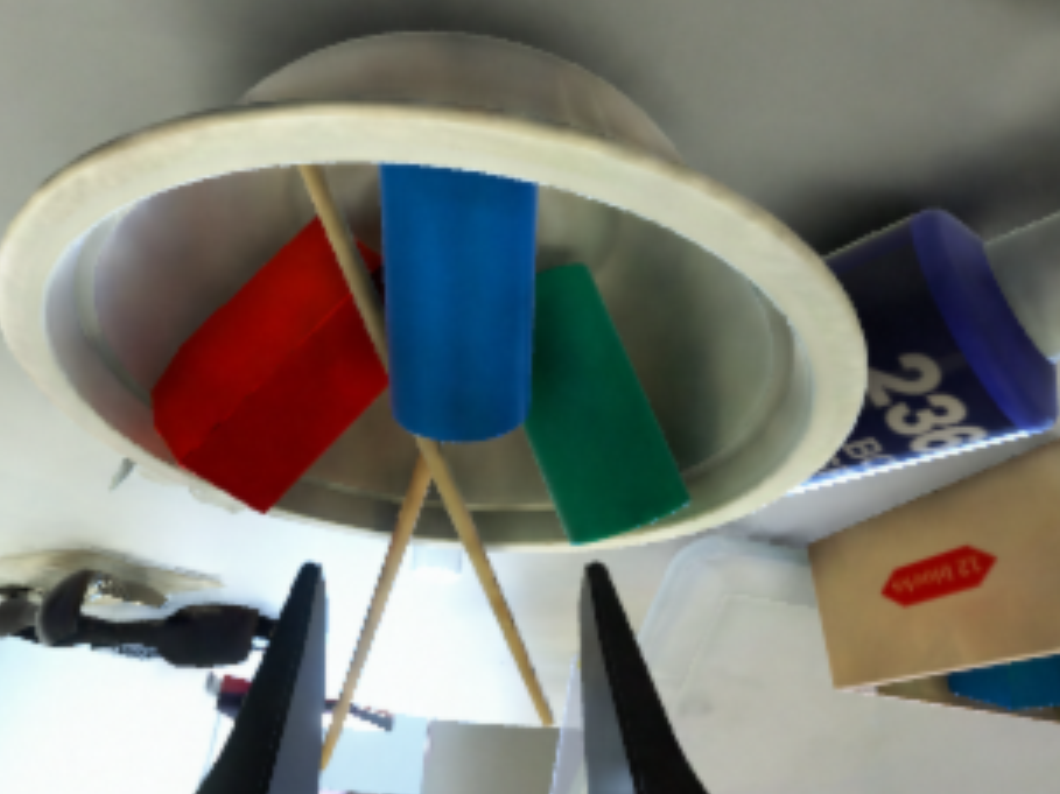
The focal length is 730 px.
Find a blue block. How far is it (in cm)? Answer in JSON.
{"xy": [432, 271], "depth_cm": 12.8}
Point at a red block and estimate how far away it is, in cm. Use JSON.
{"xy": [313, 344], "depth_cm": 15.2}
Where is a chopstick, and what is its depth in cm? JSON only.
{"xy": [435, 466], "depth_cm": 17.5}
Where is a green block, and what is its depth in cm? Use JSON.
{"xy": [613, 452], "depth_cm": 15.4}
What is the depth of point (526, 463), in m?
0.20
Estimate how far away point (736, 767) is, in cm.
37.9
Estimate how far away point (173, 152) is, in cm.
8.7
